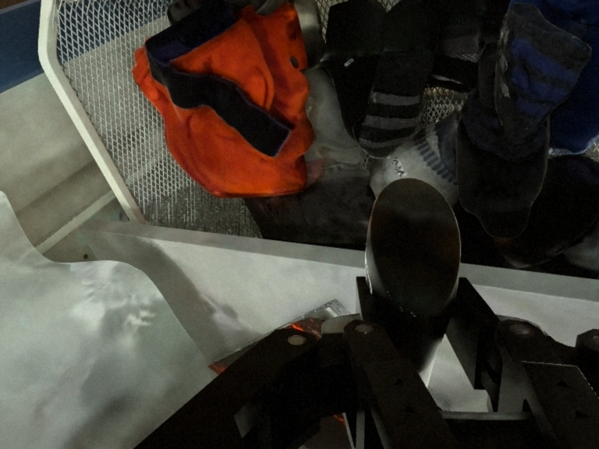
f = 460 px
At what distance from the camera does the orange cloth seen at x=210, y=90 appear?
The depth is 0.376 metres.

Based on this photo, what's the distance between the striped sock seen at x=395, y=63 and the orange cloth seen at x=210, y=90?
Roughly 0.149 metres in a straight line.

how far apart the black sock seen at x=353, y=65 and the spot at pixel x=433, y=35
0.060 metres

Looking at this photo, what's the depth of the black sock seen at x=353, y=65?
The black sock seen at x=353, y=65 sits about 0.349 metres away.

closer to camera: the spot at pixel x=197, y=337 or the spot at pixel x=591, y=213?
Pretty sure it's the spot at pixel x=591, y=213.

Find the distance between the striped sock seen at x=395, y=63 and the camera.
About 0.332 metres.

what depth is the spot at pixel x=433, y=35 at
0.321 metres from the camera.

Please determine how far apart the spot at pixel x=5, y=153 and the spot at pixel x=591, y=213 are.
I'd say 0.467 metres.

